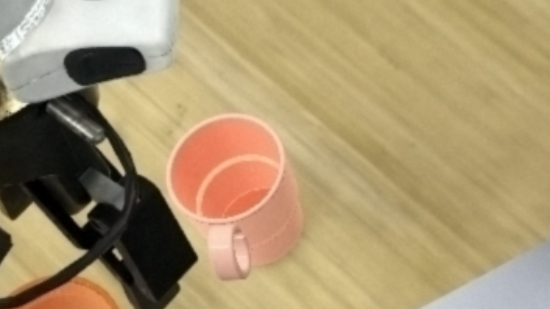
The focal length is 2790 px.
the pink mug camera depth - 1.39 m
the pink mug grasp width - 0.06 m
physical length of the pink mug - 0.08 m
